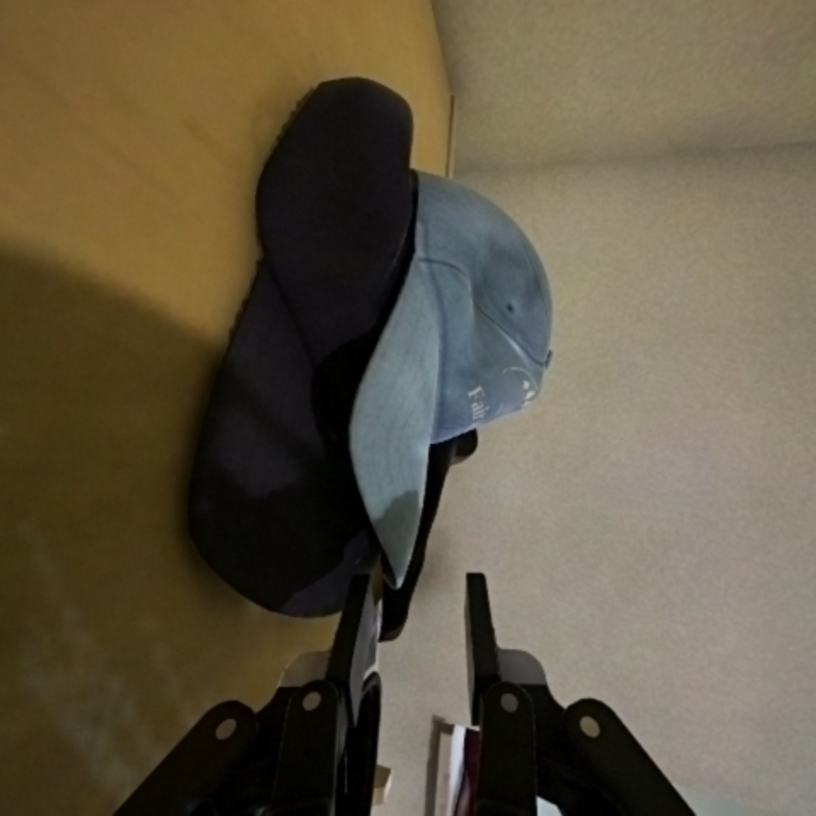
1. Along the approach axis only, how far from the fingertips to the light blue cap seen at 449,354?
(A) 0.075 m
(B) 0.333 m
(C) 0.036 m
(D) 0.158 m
(A)
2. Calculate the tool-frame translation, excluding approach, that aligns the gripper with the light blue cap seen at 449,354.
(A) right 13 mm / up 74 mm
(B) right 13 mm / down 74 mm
(A)
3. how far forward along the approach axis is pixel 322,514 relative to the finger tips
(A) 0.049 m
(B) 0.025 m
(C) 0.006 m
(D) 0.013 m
(B)
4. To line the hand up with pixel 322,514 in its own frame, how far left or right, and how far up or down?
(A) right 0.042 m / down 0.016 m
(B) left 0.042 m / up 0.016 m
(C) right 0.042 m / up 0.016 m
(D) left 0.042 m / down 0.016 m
(B)
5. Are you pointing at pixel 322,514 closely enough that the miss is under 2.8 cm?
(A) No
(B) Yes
(A)
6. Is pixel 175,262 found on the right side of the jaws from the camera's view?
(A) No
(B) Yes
(A)
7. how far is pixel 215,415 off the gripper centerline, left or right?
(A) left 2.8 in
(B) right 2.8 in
(A)
